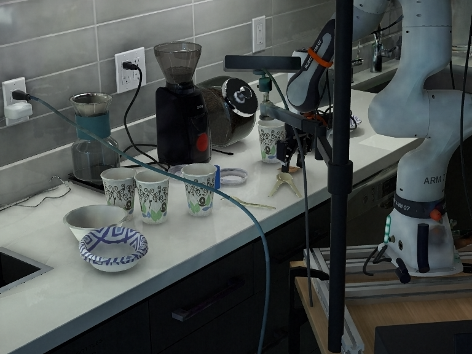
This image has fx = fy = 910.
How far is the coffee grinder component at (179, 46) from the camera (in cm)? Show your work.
Physical span ≈ 13.4 cm
Endpoints: (153, 46), (201, 46)
Span in the image = 201 - 153 = 48 px
Distance = focal length × physical span / span in the image = 910 × 13.4 / 48 = 254.0 cm
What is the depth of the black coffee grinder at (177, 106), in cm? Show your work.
Physical span ≈ 14.5 cm
Endpoints: (155, 107), (206, 106)
Span in the image = √((206 - 155)² + (107 - 106)²) = 51 px
Distance = focal length × physical span / span in the image = 910 × 14.5 / 51 = 258.7 cm
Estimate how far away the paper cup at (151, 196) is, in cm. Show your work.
Physical span ≈ 7.2 cm
Endpoints: (139, 199), (168, 193)
Span in the image = √((168 - 139)² + (199 - 193)²) = 30 px
Distance = focal length × physical span / span in the image = 910 × 7.2 / 30 = 218.4 cm
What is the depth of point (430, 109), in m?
2.00
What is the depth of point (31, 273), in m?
2.03
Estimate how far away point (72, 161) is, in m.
2.50
